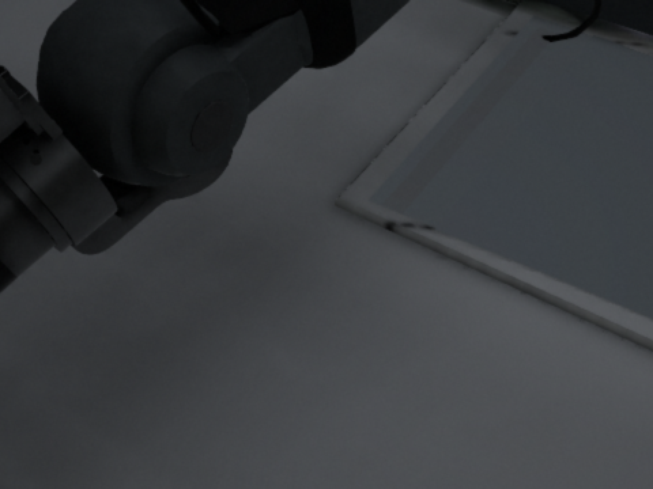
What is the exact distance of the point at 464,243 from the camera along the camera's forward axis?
25.41 inches

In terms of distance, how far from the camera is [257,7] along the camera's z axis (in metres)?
0.483

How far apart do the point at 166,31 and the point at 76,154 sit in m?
0.067

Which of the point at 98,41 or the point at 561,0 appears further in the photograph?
the point at 561,0

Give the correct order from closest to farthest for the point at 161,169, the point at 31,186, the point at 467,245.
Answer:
the point at 31,186, the point at 161,169, the point at 467,245

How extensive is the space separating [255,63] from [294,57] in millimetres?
29

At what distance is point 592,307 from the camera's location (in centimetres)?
60.7

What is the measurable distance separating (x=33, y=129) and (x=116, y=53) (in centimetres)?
4.9

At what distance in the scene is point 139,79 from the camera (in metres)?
0.456

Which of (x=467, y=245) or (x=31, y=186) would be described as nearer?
(x=31, y=186)

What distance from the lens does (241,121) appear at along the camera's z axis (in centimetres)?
49.5

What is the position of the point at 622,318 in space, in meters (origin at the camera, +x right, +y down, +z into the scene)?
(0.173, 0.043, 0.600)

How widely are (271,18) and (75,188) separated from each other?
0.121 m

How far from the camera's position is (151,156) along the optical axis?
470 millimetres

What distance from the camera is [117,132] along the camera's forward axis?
462mm

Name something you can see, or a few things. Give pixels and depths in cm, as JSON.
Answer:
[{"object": "flat gray rectangle", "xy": [578, 177], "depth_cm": 67.7}]

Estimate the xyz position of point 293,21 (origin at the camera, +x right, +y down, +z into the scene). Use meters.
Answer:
(-0.016, -0.107, 0.494)

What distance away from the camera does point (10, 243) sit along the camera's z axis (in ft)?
1.495
